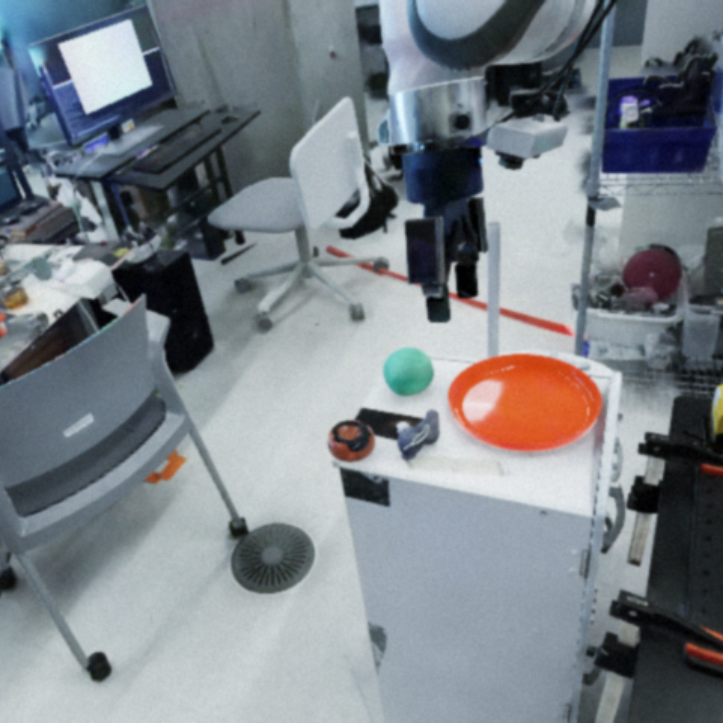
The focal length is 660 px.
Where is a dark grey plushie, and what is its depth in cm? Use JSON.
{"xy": [410, 442], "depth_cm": 78.4}
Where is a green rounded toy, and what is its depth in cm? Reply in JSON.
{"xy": [408, 371], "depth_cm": 87.4}
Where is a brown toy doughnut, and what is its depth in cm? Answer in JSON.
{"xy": [360, 442], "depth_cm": 80.7}
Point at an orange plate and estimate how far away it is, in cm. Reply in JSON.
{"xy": [518, 389], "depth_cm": 87.0}
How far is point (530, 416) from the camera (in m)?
0.823
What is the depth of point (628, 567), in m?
1.542
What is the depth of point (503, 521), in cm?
74.7
